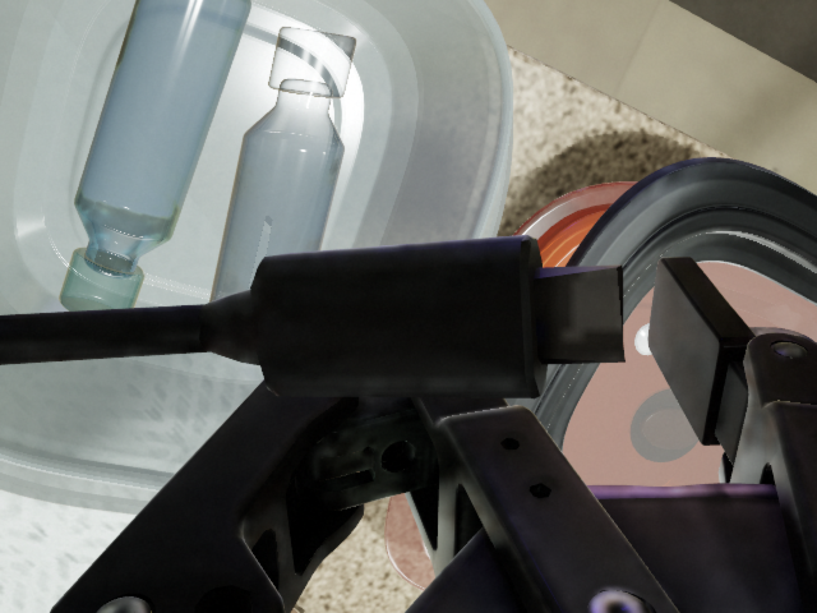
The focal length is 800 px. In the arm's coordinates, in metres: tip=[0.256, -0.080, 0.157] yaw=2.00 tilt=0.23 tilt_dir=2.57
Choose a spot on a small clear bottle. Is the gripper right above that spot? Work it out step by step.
Small clear bottle: at (158, 158)
Going straight down, the gripper lands at: (477, 228)
Gap right in the image ≈ -0.089 m
Gap up in the image ≈ 0.015 m
Image right, in the arm's axes = (cos(yaw), sin(yaw)) = (cos(2.00), sin(2.00)) = (-0.416, 0.909)
Image up, in the arm's axes = (-sin(yaw), cos(yaw)) = (-0.909, -0.416)
Move = gap right * image right + gap up * image up = -0.089 * (-0.416, 0.909) + 0.015 * (-0.909, -0.416) = (0.023, -0.087) m
Target = tip + move = (0.256, -0.080) + (0.023, -0.087) = (0.279, -0.167) m
Length of the move = sqrt(0.023^2 + (-0.087)^2) = 0.090 m
Lined up (within 0.02 m)? 0.090 >= 0.02, so no
